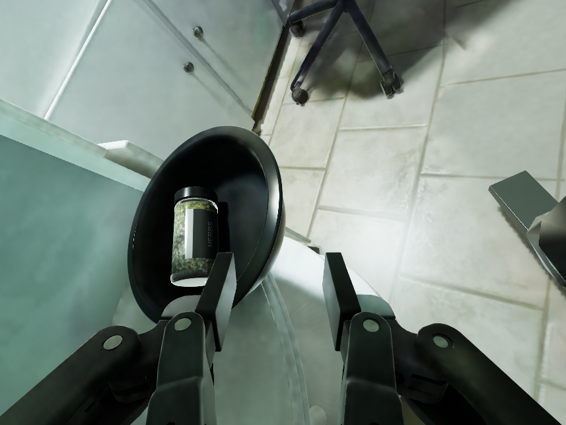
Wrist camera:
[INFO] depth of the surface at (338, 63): 1092 mm
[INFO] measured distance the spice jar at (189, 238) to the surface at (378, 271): 657 mm
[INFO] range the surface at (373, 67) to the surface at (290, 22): 495 mm
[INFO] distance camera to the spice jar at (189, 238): 232 mm
